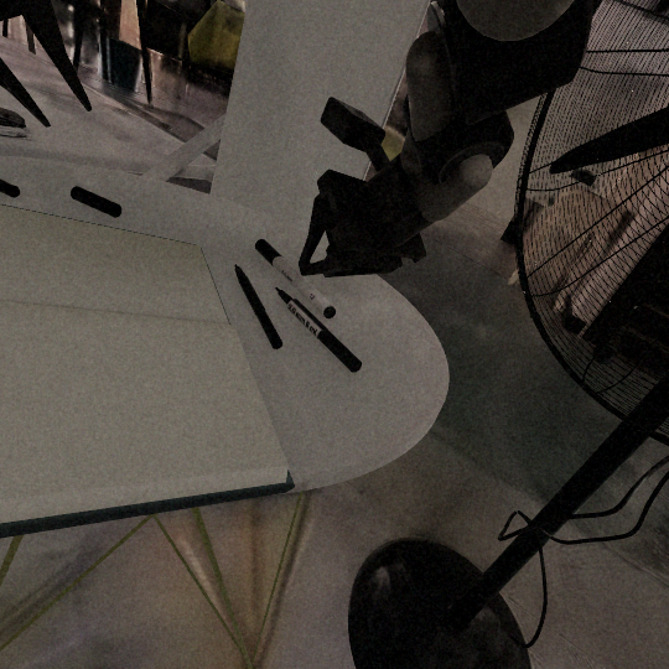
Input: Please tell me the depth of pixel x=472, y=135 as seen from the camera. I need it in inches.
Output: 9.0 in
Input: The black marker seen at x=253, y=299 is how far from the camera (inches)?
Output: 14.3 in
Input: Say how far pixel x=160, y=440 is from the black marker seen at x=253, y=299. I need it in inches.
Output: 7.2 in
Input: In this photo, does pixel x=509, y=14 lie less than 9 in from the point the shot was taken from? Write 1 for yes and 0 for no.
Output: 1
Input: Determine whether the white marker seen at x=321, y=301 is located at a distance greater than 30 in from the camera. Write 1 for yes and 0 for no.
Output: 0
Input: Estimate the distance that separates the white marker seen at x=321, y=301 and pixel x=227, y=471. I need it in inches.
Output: 9.0 in
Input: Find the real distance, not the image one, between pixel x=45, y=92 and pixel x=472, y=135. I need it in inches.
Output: 42.3 in
